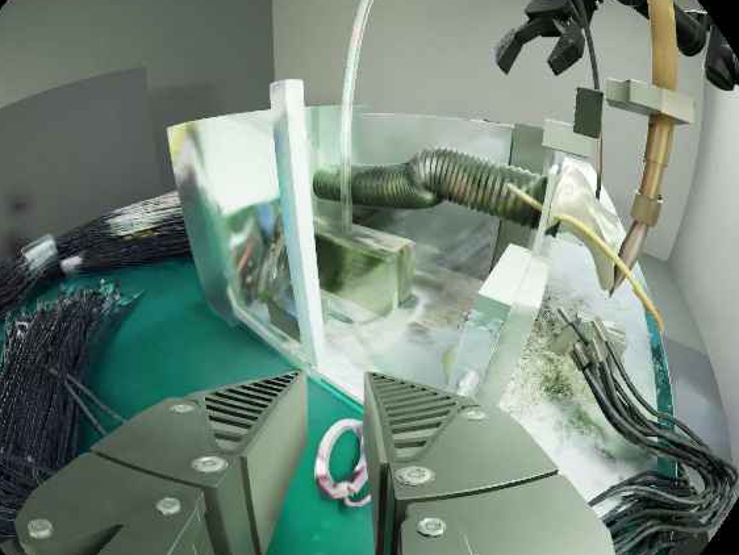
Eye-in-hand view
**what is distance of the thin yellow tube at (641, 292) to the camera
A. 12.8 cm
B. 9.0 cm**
A. 12.8 cm

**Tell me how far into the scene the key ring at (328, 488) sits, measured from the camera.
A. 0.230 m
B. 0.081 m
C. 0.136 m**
C. 0.136 m

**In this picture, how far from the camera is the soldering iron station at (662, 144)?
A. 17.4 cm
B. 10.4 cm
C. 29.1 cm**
B. 10.4 cm

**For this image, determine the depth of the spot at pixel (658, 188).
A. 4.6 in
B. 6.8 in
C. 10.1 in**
A. 4.6 in

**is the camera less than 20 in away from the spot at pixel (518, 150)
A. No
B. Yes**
B. Yes

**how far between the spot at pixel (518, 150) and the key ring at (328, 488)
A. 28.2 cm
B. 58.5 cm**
A. 28.2 cm

